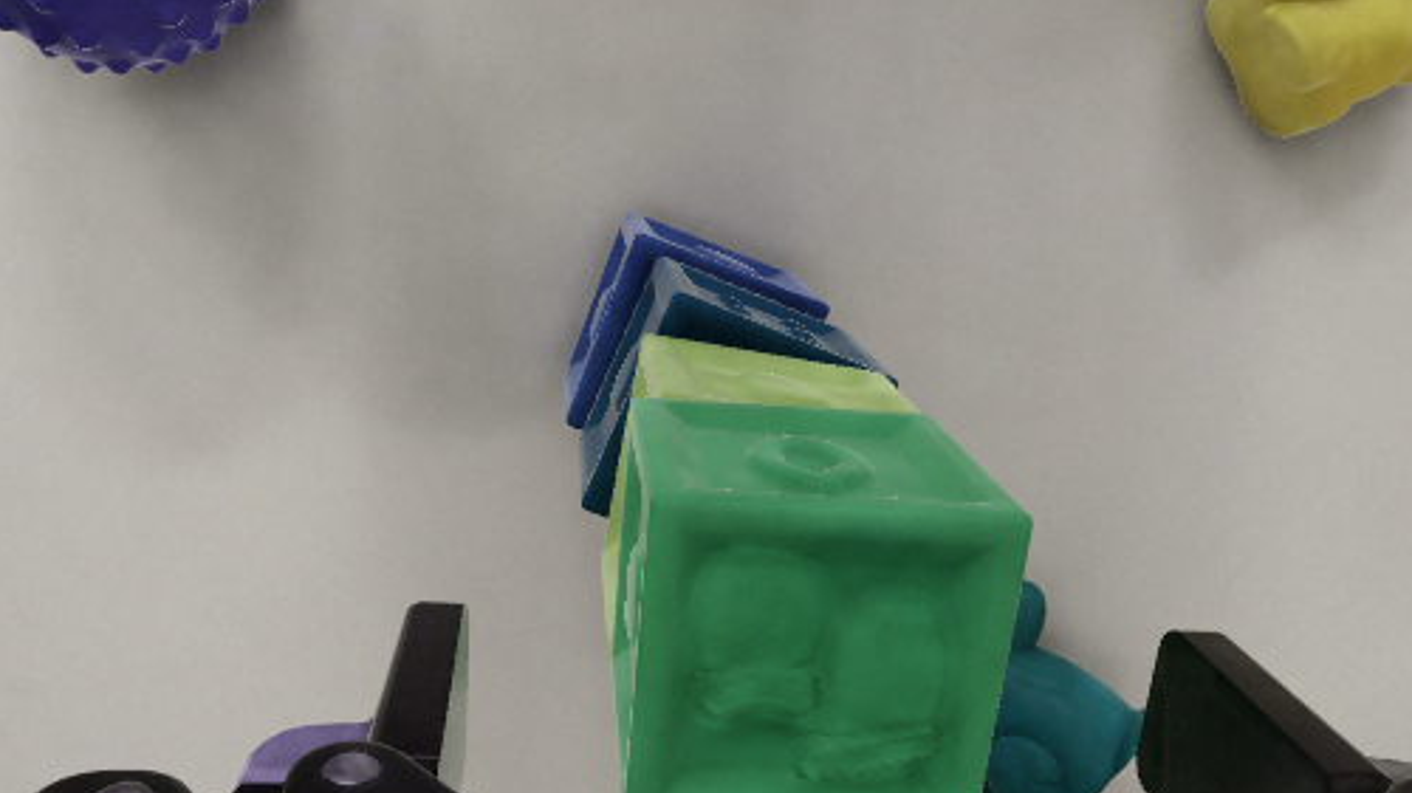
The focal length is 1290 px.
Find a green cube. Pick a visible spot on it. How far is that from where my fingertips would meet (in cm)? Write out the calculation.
Where the fingertips would meet: pixel (791, 637), depth ≈ 17.3 cm
Green cube: pixel (746, 568), depth ≈ 18.1 cm
Ahead = object depth − fingertip depth = 18.1 − 17.3 = 0.8 cm
Right of the fingertips ≈ -0.5 cm
Down from the fingertips ≈ -0.9 cm
Straight-line distance = √(ahead² + right² + down²) = √(0.8² + (-0.5)² + (-0.9)²) = 1.3 cm
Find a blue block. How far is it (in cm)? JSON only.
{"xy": [594, 354], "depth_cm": 33.4}
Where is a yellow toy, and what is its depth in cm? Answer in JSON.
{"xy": [1317, 15], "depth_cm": 32.7}
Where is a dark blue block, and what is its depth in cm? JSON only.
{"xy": [690, 309], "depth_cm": 27.6}
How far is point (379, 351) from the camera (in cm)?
38.8
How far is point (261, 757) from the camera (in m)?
0.125
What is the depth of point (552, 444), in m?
0.398
